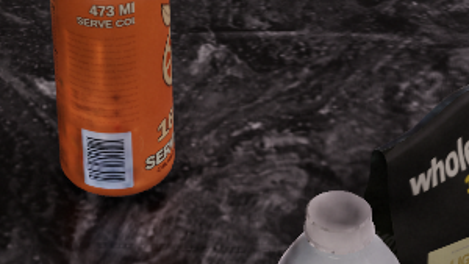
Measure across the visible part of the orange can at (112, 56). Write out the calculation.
Actual size ~ 6.4 cm
Edges: (55, 59), (170, 55)
Size in the image = sqrt((170 - 55)**2 + (59 - 55)**2) = 115 px
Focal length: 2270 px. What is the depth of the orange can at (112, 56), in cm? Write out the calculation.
Depth = focal length * actual size / size in the image = 2270 * 6.4 / 115 = 126.3 cm
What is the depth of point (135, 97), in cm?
125.9
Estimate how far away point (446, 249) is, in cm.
116.7
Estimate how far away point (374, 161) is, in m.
1.137
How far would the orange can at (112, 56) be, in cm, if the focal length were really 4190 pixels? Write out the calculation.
Depth = focal length * actual size / size in the image = 4190 * 6.4 / 115 = 233.2 cm
